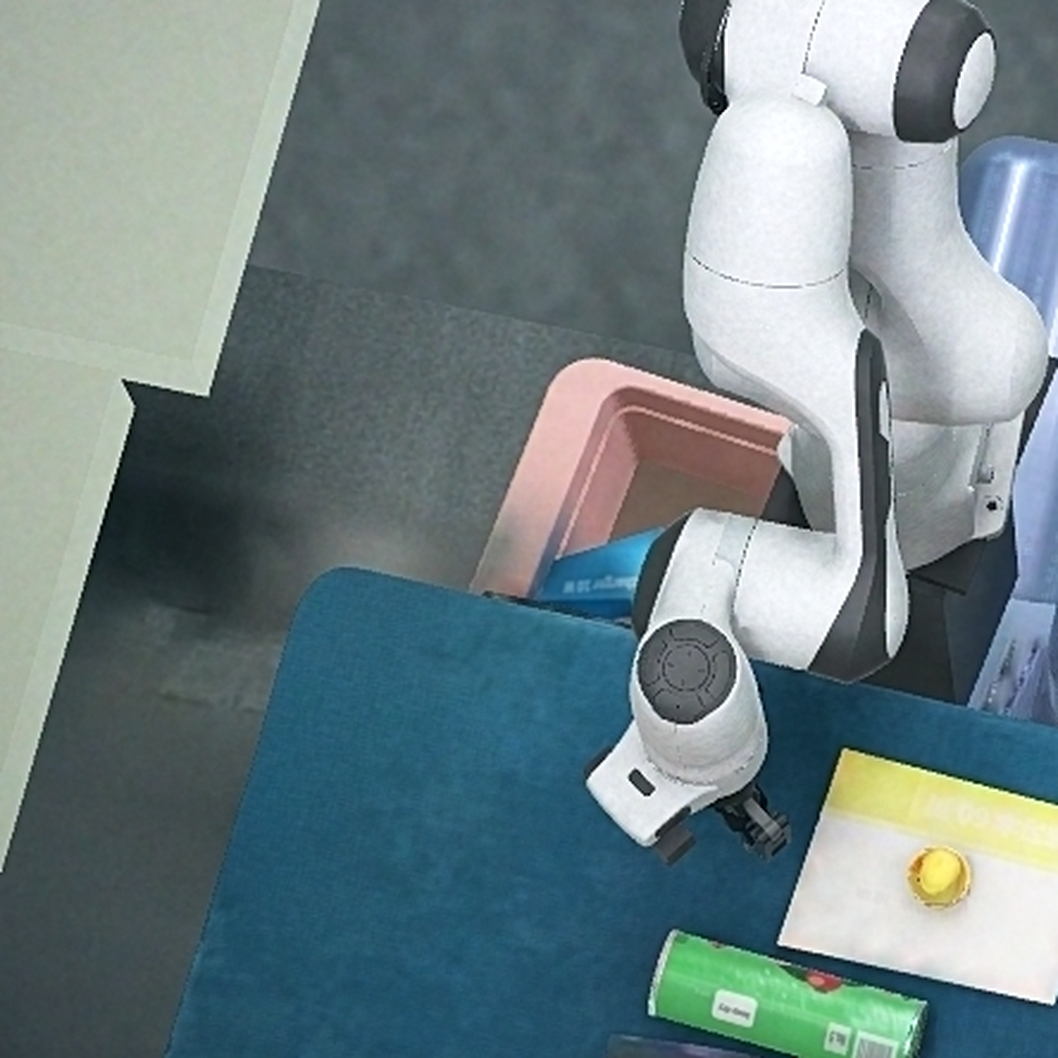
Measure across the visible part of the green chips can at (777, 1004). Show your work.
True size ≈ 20.0 cm
Edge pixels: (662, 972), (919, 1045)
Size in the image = √((919 - 662)² + (1045 - 972)²) = 267 px
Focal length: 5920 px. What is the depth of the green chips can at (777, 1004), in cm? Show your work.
Depth = focal length · true size / size in the image = 5920 · 20.0 / 267 = 443.4 cm
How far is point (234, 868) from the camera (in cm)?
453.0
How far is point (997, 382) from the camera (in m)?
4.22
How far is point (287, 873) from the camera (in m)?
4.53
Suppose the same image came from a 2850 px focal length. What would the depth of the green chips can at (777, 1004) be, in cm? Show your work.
Depth = focal length · true size / size in the image = 2850 · 20.0 / 267 = 213.5 cm
